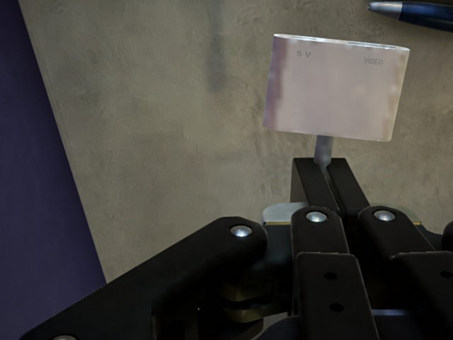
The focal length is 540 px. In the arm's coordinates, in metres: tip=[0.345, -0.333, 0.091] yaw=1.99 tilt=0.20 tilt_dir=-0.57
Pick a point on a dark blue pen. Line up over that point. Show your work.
Dark blue pen: at (432, 16)
Going straight down, the gripper lands at: (320, 70)
Error right in the picture: about 0.045 m
Error up in the picture: about 0.032 m
Picture right, in the arm's axes = (cos(yaw), sin(yaw)) = (cos(1.99), sin(1.99)) = (-0.407, 0.913)
Picture up, in the arm's axes = (-sin(yaw), cos(yaw)) = (-0.913, -0.407)
Move = error right * picture right + error up * picture up = 0.045 * (-0.407, 0.913) + 0.032 * (-0.913, -0.407) = (-0.048, 0.028) m
Goal = tip + move = (0.345, -0.333) + (-0.048, 0.028) = (0.297, -0.305) m
Length of the move = sqrt((-0.048)^2 + 0.028^2) = 0.056 m
Lined up before the move (within 0.02 m)? 0.056 >= 0.02, so no
